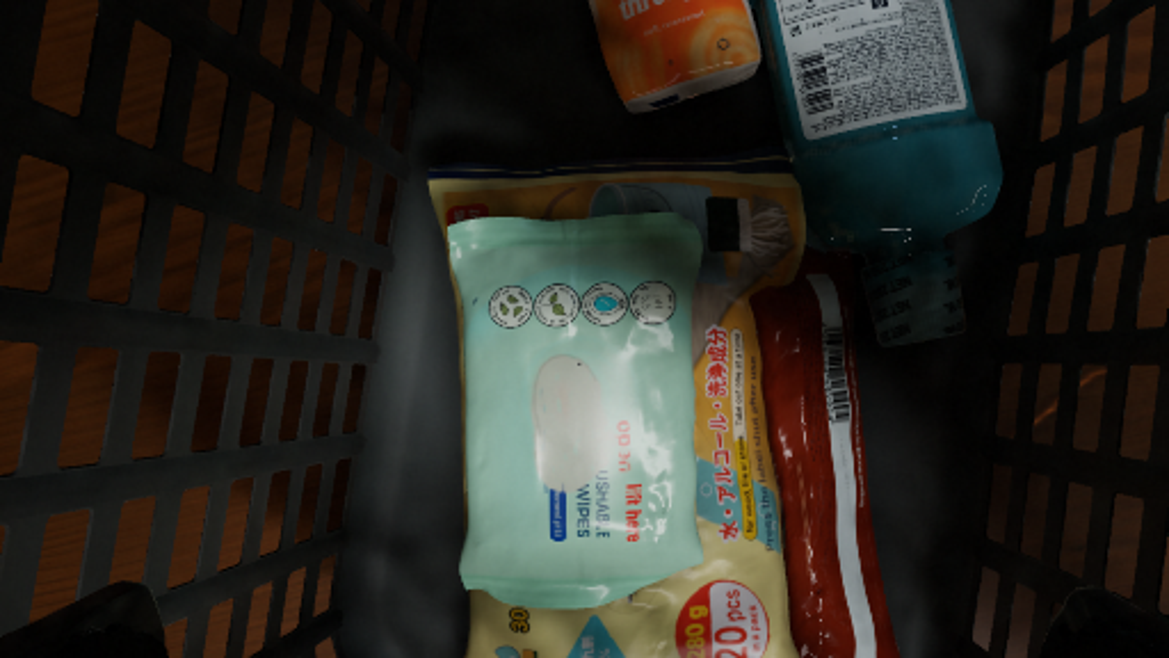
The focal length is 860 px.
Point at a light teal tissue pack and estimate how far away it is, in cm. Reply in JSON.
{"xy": [530, 295], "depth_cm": 27.5}
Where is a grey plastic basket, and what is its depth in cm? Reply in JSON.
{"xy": [542, 55], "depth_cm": 35.0}
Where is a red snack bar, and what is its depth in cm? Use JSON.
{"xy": [827, 526], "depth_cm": 30.4}
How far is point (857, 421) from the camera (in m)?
0.311
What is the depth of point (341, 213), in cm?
28.9
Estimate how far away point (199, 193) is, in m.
0.212
